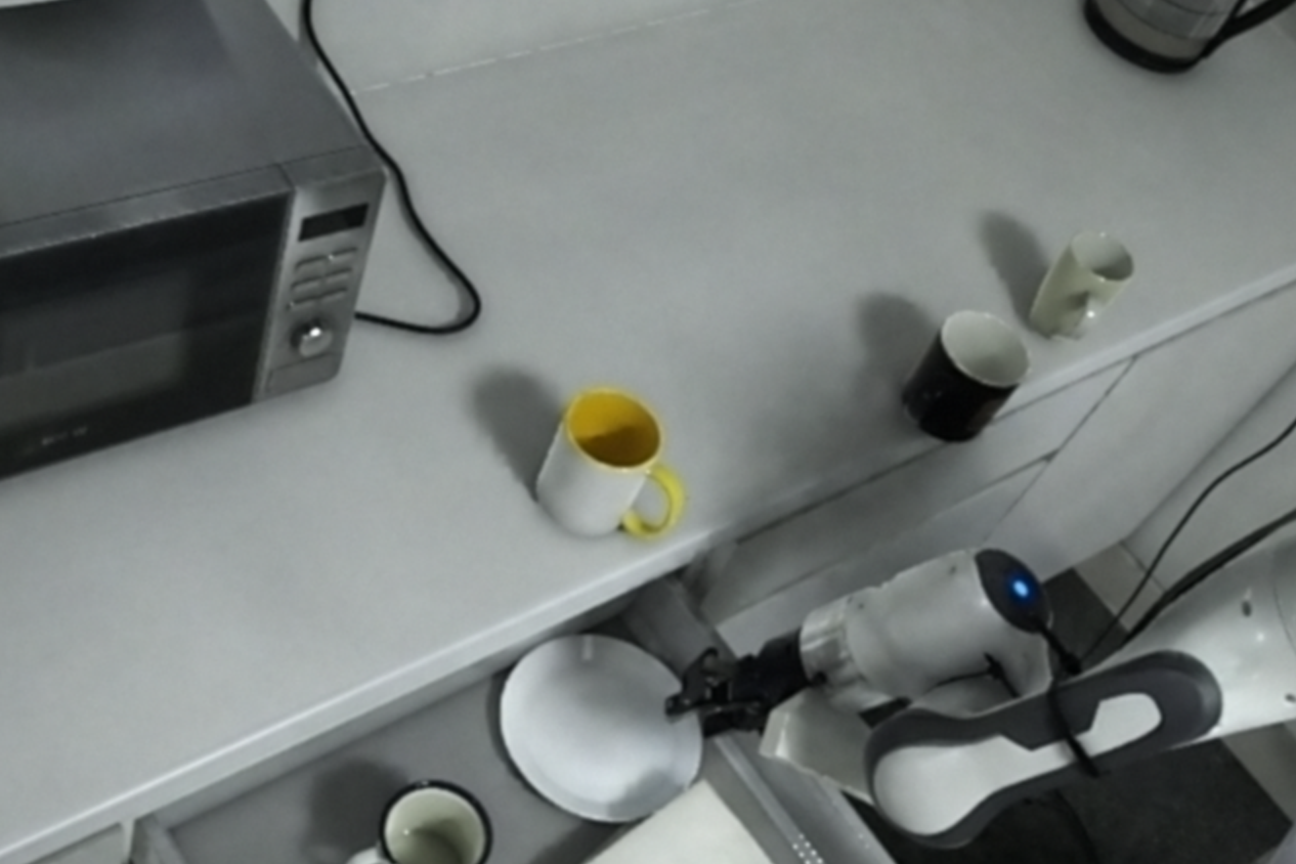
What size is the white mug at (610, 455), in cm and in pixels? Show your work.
Actual size ≈ 11.7 cm
Edge pixels: (606, 531), (615, 391)
Size in pixels = √((615 − 606)² + (531 − 391)²) = 140 px
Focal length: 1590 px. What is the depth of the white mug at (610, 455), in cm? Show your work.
Distance = focal length × actual size ÷ size in pixels = 1590 × 11.7 ÷ 140 = 132.9 cm
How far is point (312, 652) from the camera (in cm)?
119.4
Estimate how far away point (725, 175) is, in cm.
163.5
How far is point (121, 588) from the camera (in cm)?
118.1
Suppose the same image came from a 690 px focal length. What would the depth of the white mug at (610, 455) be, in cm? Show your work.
Distance = focal length × actual size ÷ size in pixels = 690 × 11.7 ÷ 140 = 57.7 cm
